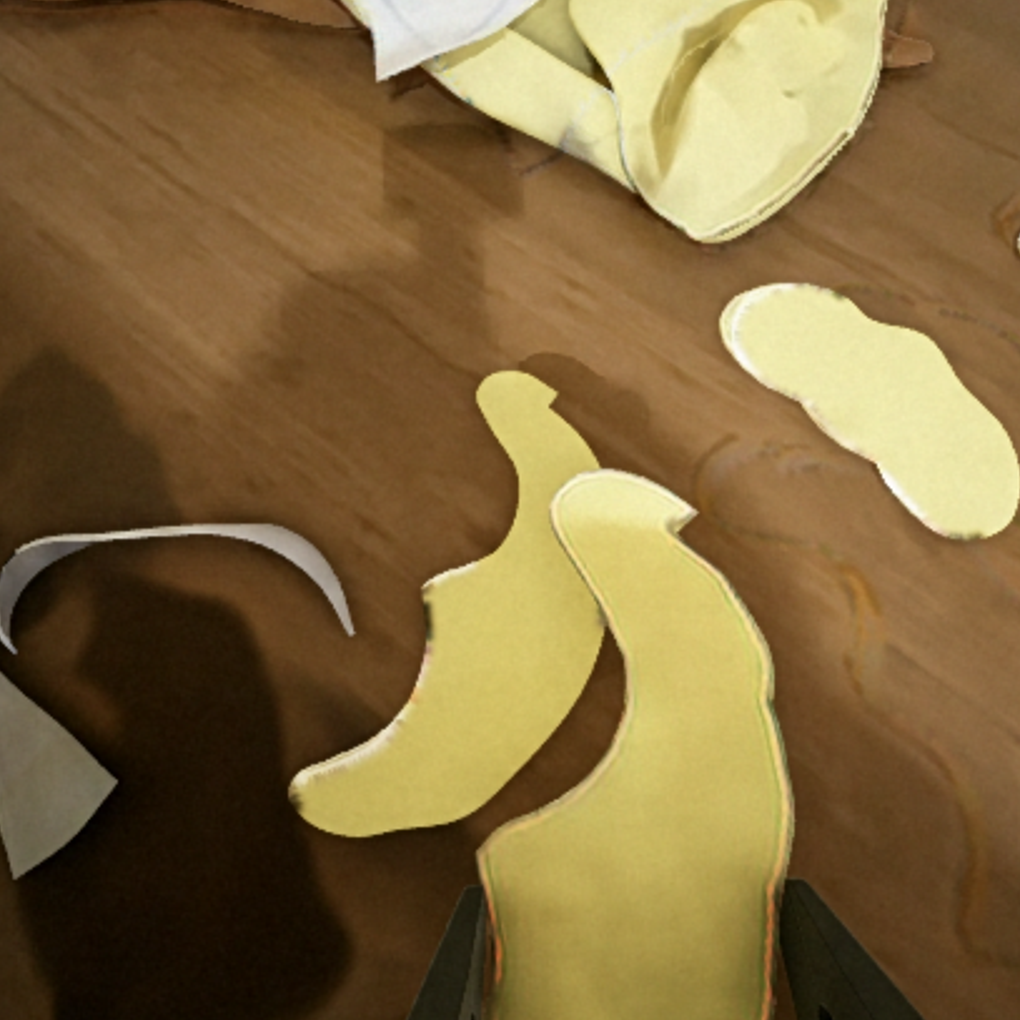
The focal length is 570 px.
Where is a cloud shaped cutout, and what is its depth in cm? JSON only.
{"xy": [808, 337], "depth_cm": 18.9}
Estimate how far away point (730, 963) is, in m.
0.10
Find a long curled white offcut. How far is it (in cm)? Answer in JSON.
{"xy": [281, 542], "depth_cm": 16.6}
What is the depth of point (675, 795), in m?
0.10
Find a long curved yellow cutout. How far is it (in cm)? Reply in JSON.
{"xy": [512, 640], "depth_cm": 16.1}
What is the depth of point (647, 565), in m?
0.12
